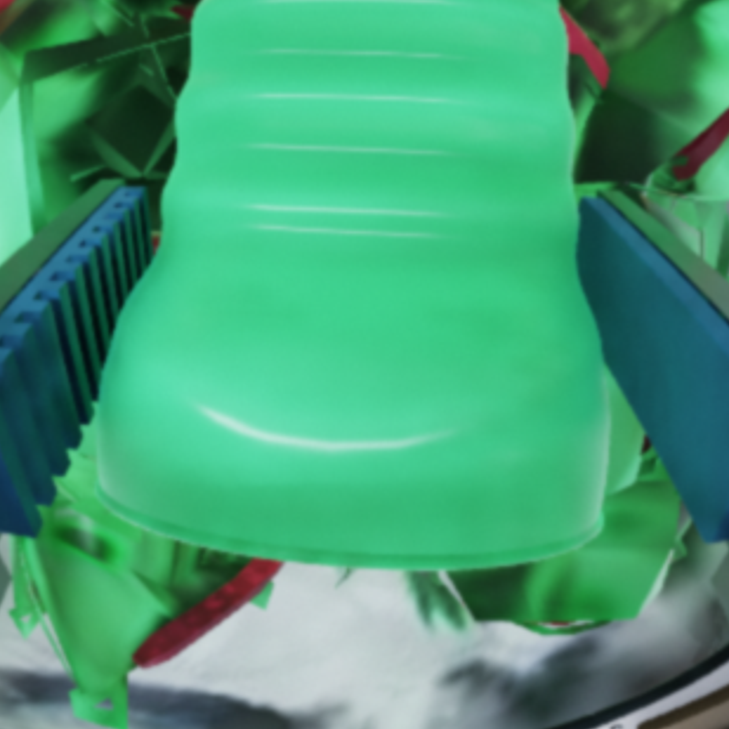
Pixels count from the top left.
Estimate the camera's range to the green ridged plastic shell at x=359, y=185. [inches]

That's 2.8 inches.

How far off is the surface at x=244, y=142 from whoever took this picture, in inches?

The camera is 3.0 inches from the surface at x=244, y=142.

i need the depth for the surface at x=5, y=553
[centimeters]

Its depth is about 27.9 centimeters.

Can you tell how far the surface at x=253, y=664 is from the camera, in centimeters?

Approximately 24.2 centimeters.

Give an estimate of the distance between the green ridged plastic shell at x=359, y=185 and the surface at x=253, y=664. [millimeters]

~229 millimeters

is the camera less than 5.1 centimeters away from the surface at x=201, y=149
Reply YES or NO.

NO

